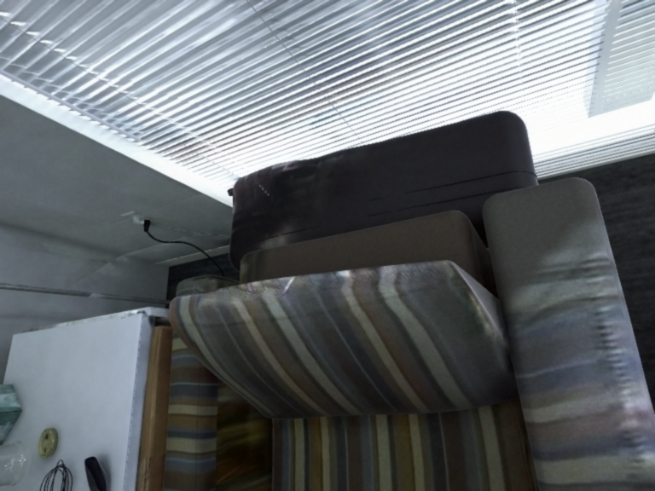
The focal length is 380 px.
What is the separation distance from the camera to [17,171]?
100.3cm

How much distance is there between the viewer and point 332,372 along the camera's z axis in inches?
25.68

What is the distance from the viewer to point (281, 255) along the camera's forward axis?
0.833 metres

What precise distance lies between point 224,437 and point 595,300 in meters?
0.745

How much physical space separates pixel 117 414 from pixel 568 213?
37.48 inches

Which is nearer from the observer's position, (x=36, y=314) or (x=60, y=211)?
(x=60, y=211)

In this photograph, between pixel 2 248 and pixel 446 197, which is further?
pixel 2 248

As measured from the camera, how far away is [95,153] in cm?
93.8

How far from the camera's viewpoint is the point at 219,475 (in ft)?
2.598

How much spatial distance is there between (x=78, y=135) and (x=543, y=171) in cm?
122.8

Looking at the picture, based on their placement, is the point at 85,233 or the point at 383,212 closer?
the point at 383,212

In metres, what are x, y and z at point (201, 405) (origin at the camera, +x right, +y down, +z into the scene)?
(-0.264, 0.336, 0.796)

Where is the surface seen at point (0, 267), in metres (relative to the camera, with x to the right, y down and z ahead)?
(-1.132, 0.075, 1.313)

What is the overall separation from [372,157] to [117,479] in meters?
0.887

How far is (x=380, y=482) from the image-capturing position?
753mm

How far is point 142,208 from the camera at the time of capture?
4.105ft

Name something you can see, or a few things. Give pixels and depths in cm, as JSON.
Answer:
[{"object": "thin grey rod", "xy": [139, 299], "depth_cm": 137.8}, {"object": "black spoon", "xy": [93, 475], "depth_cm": 79.8}, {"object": "gold lid", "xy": [49, 439], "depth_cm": 91.0}, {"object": "striped back cushion", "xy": [376, 342], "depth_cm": 57.3}]

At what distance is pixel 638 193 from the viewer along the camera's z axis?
1033 millimetres
